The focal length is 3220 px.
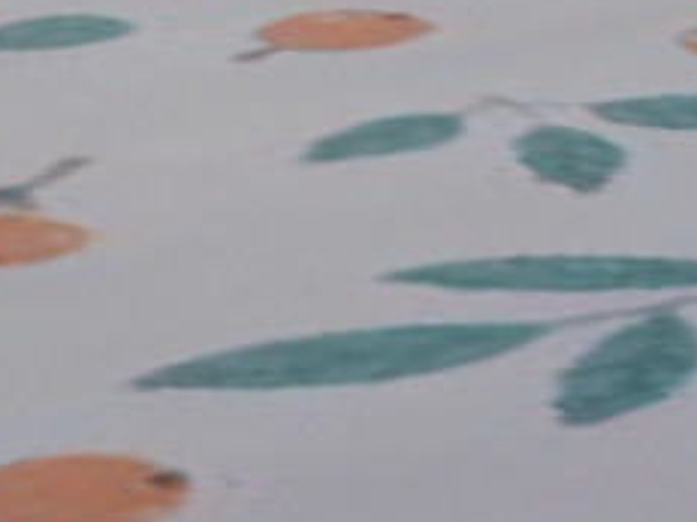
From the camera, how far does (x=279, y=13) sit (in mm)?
472

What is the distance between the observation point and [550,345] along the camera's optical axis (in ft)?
1.047

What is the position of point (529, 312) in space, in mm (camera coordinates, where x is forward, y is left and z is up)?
(330, -19, -5)

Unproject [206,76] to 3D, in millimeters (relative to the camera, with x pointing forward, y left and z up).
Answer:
(438, 19, 25)

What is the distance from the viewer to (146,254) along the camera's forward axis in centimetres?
35.9

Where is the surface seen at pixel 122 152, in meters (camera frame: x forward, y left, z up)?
(0.403, 0.028, 0.014)

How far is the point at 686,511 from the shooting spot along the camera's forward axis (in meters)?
0.275

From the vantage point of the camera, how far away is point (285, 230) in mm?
364

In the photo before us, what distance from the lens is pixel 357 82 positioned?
0.428 m

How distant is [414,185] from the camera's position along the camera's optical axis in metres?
0.378

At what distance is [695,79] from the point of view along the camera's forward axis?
1.368 ft

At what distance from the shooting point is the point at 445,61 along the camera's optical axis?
43.6 centimetres
